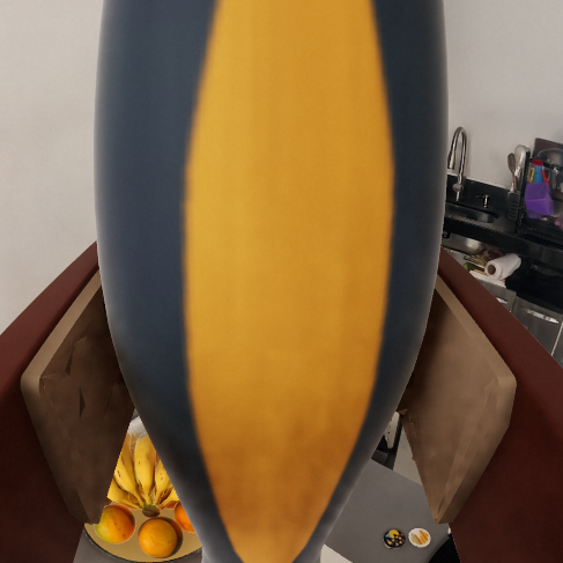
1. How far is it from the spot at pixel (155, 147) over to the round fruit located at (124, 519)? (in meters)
0.728 m
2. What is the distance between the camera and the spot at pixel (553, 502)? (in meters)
0.026 m
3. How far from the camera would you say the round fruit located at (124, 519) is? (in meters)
0.594 m
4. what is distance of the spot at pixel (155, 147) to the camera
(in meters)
0.030 m
